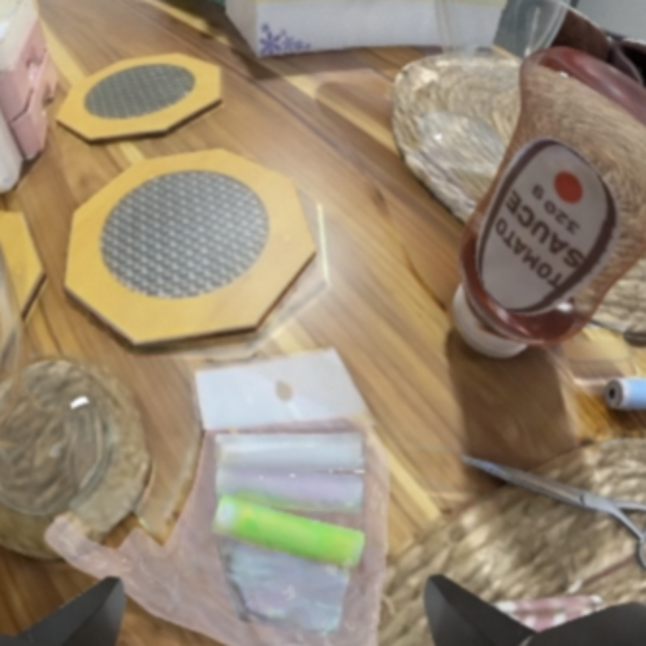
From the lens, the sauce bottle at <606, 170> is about 10.5 cm away.
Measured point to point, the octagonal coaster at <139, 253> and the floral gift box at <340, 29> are 30.1 cm apart.
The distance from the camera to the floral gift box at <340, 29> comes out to 34.8 cm.
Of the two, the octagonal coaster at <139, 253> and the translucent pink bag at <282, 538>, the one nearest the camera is the translucent pink bag.
